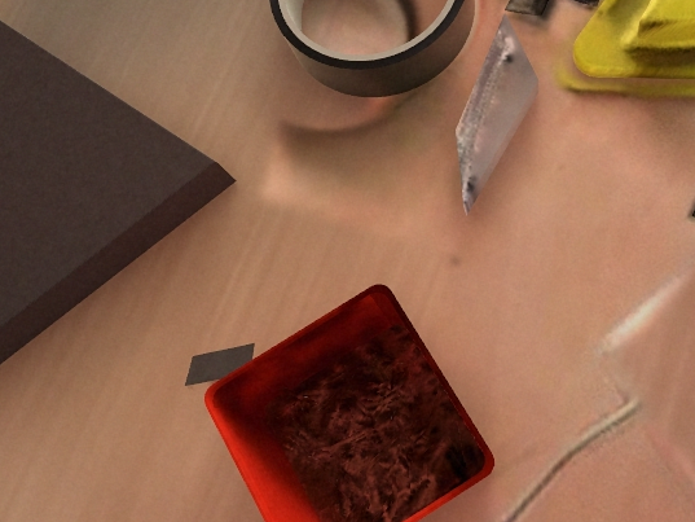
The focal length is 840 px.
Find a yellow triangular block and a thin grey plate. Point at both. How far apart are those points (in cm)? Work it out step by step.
Yellow triangular block: at (652, 26), depth ≈ 35.5 cm
Thin grey plate: at (491, 114), depth ≈ 36.0 cm
Gap across the image ≈ 7.7 cm
Depth gap = 36.0 - 35.5 = 0.5 cm
Straight-line distance = √(gap across the image² + depth gap²) = √(7.7² + 0.5²) = 7.7 cm
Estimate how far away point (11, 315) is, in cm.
34.5
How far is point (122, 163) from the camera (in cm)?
36.1
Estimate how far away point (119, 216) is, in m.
0.353
